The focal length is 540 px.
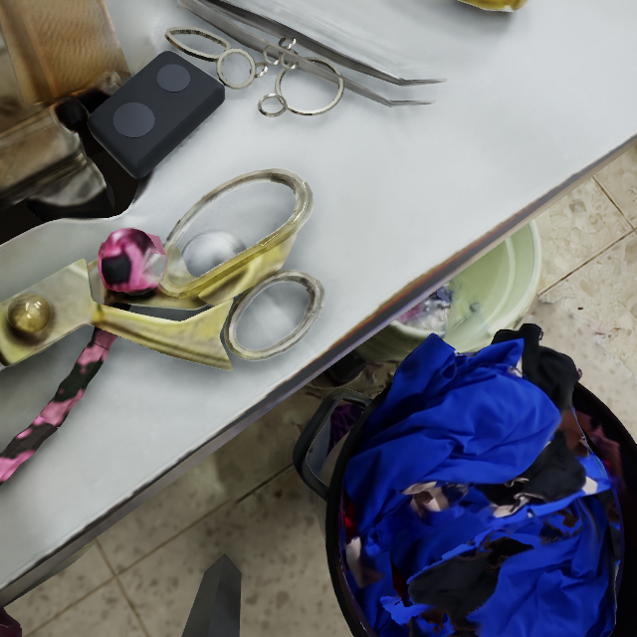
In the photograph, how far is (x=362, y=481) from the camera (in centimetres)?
55.8

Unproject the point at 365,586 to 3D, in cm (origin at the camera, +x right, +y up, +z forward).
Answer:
(4.9, -28.0, 56.8)

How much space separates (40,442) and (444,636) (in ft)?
1.712

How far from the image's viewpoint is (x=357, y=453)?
56.4 centimetres

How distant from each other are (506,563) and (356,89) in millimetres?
515

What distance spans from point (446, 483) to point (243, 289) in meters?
0.410

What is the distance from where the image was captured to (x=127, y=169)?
0.681ft

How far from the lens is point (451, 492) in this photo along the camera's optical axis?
54.1 centimetres

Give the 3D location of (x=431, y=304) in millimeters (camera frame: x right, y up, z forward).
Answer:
(173, 22, 833)

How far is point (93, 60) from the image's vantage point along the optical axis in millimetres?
202

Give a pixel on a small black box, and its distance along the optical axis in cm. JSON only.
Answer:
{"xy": [159, 109], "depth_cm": 21.0}

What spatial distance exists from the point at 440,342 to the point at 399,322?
0.201 metres

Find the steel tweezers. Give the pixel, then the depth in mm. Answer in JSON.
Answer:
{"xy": [215, 15], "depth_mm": 229}

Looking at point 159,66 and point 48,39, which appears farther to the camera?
point 159,66

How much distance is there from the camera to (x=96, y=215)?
0.214 meters

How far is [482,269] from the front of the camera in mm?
907

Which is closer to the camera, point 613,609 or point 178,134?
point 178,134

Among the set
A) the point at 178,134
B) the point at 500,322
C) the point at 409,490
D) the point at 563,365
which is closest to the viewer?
the point at 178,134

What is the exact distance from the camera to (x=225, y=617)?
577 mm
